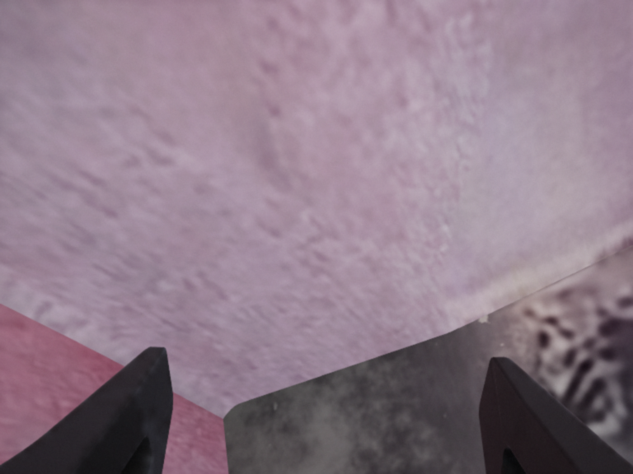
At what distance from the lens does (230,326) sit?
342 mm

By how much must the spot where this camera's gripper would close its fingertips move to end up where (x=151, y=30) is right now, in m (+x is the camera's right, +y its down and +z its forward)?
(-0.055, -0.091, 0.090)

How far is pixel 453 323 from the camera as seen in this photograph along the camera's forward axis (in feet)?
1.226

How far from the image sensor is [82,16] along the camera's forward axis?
0.191 m

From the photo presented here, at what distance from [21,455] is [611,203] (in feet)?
1.056

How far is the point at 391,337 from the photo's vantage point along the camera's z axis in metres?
0.377

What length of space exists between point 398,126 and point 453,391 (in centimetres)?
17.8

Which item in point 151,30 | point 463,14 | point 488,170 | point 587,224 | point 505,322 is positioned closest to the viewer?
point 151,30

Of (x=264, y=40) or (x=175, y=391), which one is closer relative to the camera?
(x=264, y=40)

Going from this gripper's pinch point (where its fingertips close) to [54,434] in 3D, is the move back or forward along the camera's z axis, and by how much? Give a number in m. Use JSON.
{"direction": "back", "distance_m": 0.033}

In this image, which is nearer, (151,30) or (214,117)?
(151,30)

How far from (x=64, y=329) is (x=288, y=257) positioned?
11.7cm

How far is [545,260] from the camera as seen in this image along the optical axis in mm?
350

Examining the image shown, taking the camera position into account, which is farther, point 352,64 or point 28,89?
point 352,64

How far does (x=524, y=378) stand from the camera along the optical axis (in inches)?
3.79

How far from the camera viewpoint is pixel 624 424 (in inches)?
12.61

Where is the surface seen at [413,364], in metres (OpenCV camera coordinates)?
(0.059, 0.078, 0.380)

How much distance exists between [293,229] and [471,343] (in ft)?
0.483

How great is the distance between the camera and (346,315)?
13.86 inches

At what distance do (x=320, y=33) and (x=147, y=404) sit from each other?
0.517 ft

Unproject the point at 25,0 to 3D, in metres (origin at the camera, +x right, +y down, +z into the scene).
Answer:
(-0.086, -0.070, 0.183)

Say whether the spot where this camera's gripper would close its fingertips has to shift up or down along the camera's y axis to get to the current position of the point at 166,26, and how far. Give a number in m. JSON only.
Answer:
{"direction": "up", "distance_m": 0.093}

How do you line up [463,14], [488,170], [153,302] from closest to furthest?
[463,14] → [488,170] → [153,302]

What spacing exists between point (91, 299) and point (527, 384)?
252mm

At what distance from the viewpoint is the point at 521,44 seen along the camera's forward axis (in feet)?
0.799

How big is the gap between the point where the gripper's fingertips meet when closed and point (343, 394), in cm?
29.1

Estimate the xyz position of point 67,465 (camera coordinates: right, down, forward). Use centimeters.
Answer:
(-2.8, 2.6, 7.0)
